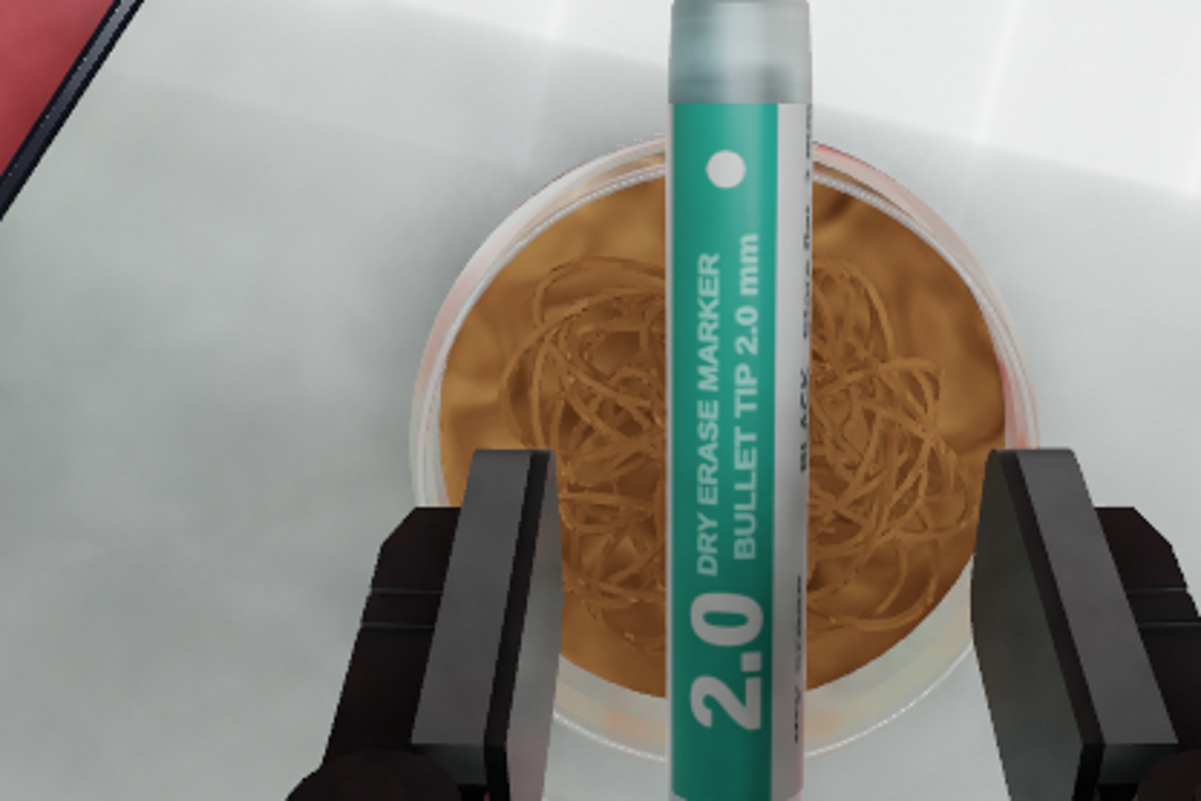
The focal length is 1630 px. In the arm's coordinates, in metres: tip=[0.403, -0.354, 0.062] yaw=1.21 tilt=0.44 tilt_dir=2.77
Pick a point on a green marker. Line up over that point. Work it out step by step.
Green marker: pixel (738, 525)
Spot straight below the gripper: (752, 477)
Error right in the image ≈ -0.001 m
Error up in the image ≈ -0.006 m
Image right, in the arm's axes = (cos(yaw), sin(yaw)) = (cos(1.21), sin(1.21)) = (0.353, 0.936)
Image up, in the arm's axes = (-sin(yaw), cos(yaw)) = (-0.936, 0.353)
Move = error right × image right + error up × image up = -0.001 × (0.353, 0.936) + (-0.006) × (-0.936, 0.353) = (0.005, -0.003) m
Goal = tip + move = (0.403, -0.354) + (0.005, -0.003) = (0.408, -0.357) m
Length of the move = √(0.005² + (-0.003)²) = 0.006 m
Lined up to begin with (within 0.02 m)? 0.006 < 0.02, so yes
